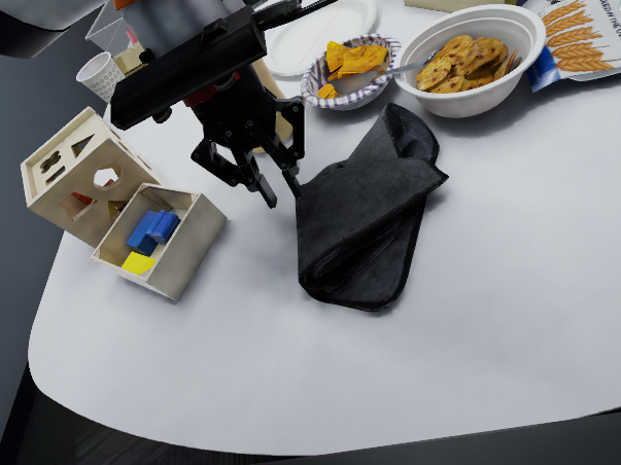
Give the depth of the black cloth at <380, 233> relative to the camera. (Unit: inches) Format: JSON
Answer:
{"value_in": 15.6}
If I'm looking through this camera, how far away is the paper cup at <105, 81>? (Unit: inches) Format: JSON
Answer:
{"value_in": 29.6}
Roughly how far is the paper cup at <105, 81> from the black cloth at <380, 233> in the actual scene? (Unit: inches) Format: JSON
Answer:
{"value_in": 27.0}
